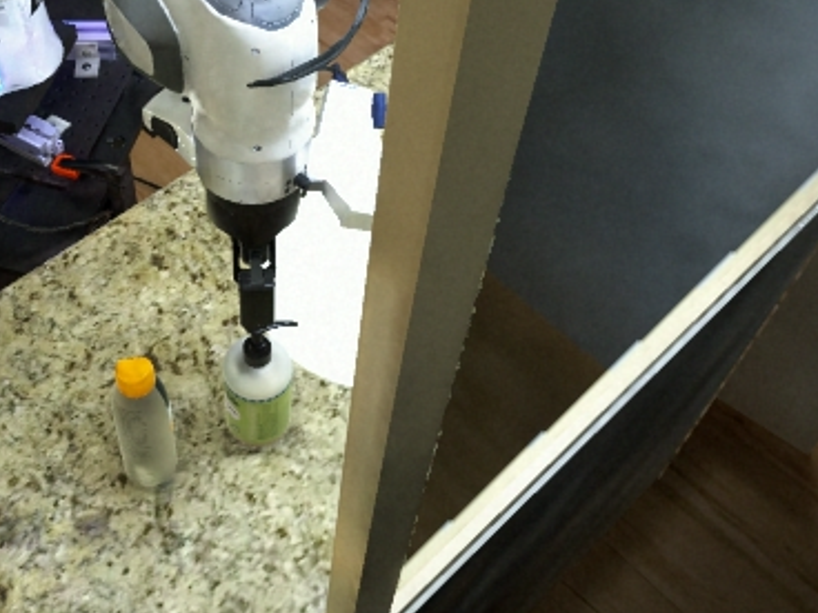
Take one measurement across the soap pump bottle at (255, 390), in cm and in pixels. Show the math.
Real size: about 6.3 cm
Edges: (225, 390), (291, 390)
Apparent size = 291 - 225 = 66 px
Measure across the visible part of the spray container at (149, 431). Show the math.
Real size: about 5.1 cm
Edges: (117, 438), (173, 427)
Apparent size = sqrt((173 - 117)^2 + (438 - 427)^2) = 57 px
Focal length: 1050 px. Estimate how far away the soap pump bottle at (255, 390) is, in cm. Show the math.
Depth = focal length * real size / apparent size = 1050 * 6.3 / 66 = 100.2 cm
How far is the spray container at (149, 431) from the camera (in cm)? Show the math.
Depth = focal length * real size / apparent size = 1050 * 5.1 / 57 = 93.9 cm
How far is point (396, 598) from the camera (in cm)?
86.2
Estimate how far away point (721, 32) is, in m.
0.528
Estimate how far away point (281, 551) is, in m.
1.010
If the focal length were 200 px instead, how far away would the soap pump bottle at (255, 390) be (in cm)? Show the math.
Depth = focal length * real size / apparent size = 200 * 6.3 / 66 = 19.1 cm
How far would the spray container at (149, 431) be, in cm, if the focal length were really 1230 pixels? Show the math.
Depth = focal length * real size / apparent size = 1230 * 5.1 / 57 = 110.1 cm
